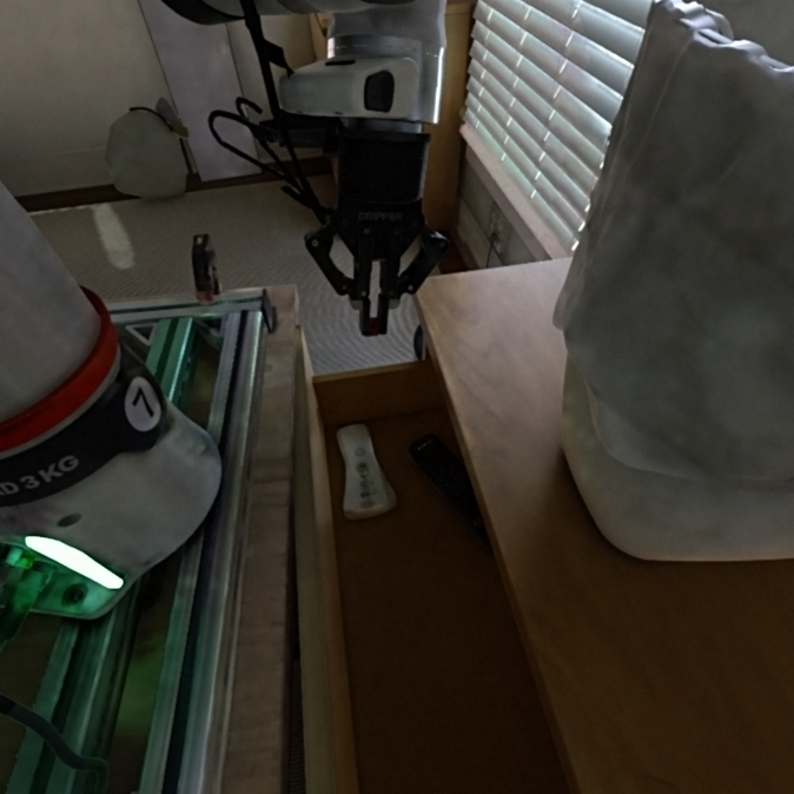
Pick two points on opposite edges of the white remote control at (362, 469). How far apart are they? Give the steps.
True span ≈ 13.1 cm
Endpoints: (354, 425), (372, 515)
Span in pixels = √((372 - 354)² + (515 - 425)²) = 92 px
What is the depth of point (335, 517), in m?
0.572
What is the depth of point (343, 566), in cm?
53.4
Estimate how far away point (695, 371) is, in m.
0.138
